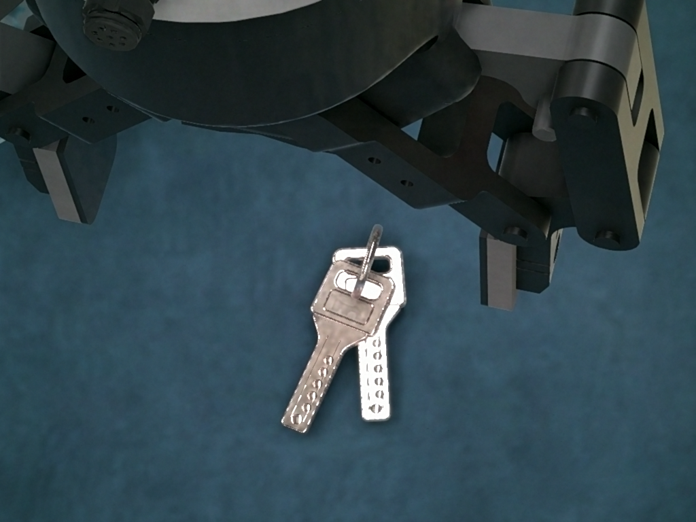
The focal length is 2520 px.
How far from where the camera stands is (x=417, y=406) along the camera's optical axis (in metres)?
0.594

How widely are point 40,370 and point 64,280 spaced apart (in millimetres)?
24

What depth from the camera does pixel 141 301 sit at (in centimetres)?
60.8

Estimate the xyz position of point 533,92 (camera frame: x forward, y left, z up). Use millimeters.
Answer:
(448, -33, 30)

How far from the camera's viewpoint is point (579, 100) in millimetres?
431

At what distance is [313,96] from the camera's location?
1.347ft

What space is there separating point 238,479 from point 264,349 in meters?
0.033

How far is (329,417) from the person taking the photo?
0.593 metres

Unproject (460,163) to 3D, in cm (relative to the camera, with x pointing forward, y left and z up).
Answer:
(46.7, -2.1, 1.8)

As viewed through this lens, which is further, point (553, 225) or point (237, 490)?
point (237, 490)

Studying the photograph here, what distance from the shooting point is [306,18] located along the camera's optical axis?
15.28 inches

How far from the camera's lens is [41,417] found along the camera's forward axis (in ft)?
1.959

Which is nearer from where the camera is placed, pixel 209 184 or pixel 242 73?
pixel 242 73

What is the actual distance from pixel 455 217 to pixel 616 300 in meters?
0.044

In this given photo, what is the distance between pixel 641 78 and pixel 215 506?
180 mm

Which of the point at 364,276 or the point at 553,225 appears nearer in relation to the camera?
the point at 553,225

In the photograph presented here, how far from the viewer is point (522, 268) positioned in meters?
0.513
